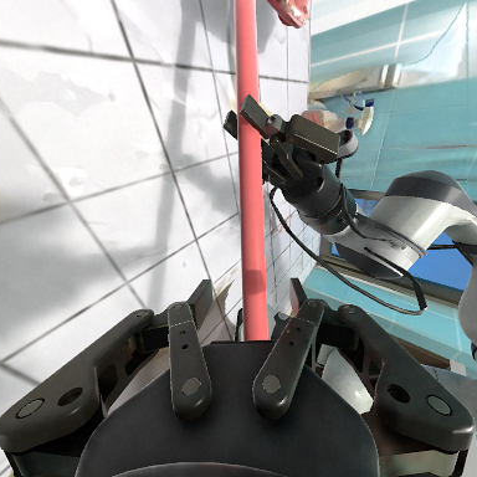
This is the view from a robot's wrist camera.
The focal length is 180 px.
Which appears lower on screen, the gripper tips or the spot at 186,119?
The gripper tips are lower in the shot.

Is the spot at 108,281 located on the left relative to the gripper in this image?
yes

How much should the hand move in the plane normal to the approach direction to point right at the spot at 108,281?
It's 23.8 cm left and 5.8 cm down.

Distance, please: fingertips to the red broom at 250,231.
5.1 cm away.

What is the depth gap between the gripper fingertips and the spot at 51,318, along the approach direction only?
Approx. 6.9 cm.

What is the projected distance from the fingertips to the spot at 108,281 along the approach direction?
Close to 12.3 cm.

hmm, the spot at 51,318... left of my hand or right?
left

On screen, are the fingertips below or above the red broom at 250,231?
The fingertips appear below the red broom at 250,231 in the shot.

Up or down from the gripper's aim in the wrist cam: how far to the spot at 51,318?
You need 8.7 cm down.

